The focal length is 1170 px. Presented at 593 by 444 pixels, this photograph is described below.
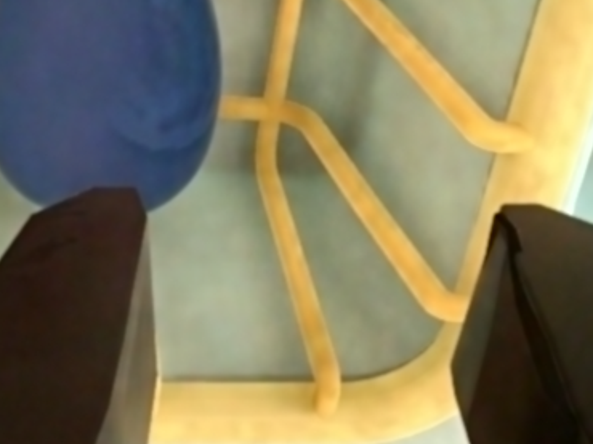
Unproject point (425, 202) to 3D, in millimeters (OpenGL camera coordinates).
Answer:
(19, 3, -173)

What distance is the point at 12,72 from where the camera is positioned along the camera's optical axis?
0.494ft

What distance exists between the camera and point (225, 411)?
0.156 m

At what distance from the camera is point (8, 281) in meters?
0.104

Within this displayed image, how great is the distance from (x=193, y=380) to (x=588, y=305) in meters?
0.072

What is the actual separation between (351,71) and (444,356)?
5.9cm

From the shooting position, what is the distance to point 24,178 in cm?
15.7

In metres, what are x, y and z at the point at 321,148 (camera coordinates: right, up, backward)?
(0.004, 0.012, -0.182)

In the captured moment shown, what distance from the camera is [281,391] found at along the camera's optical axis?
0.161 metres

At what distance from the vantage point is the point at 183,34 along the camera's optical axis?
151 millimetres

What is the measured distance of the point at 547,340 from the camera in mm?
101

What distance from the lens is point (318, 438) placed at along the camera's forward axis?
160mm

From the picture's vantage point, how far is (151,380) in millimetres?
122

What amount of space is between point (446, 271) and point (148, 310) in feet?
0.200

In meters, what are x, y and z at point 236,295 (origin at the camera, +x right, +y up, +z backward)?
(-0.009, -0.011, -0.178)

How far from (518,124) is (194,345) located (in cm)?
5.8

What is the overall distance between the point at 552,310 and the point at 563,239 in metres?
0.014
